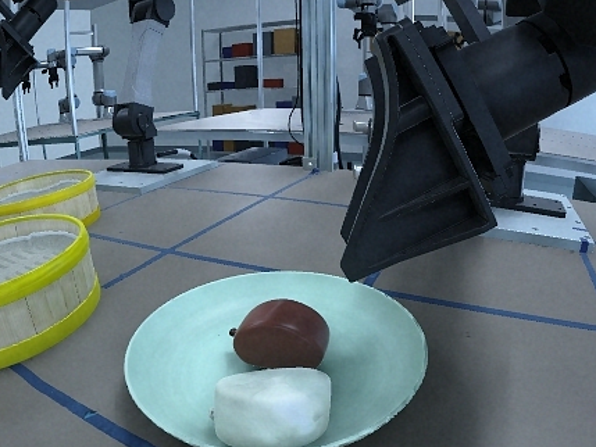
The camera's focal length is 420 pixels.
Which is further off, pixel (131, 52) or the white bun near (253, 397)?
pixel (131, 52)
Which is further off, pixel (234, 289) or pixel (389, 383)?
pixel (234, 289)
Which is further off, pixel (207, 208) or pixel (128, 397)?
pixel (207, 208)
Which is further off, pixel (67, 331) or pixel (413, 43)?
pixel (67, 331)
